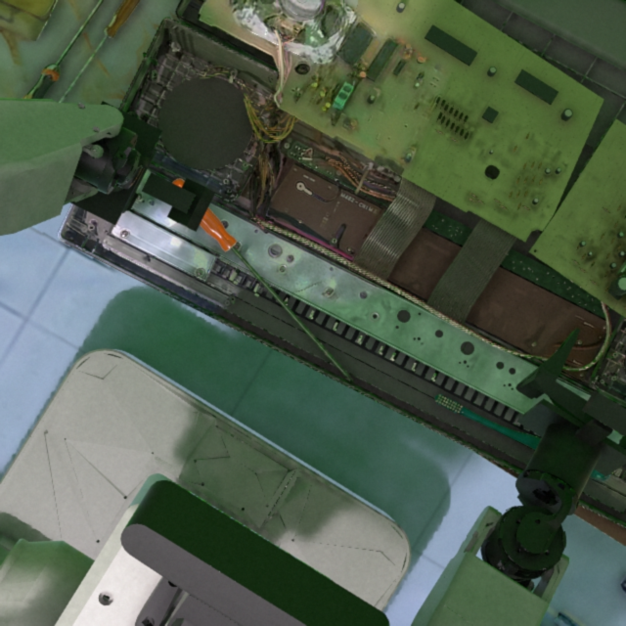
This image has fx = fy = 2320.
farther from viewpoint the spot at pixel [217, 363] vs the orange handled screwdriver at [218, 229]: the spot at pixel [217, 363]
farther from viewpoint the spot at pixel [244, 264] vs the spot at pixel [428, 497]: the spot at pixel [428, 497]
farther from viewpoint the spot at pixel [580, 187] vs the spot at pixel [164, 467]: the spot at pixel [164, 467]
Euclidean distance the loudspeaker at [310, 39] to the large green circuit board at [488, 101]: 0.19 meters
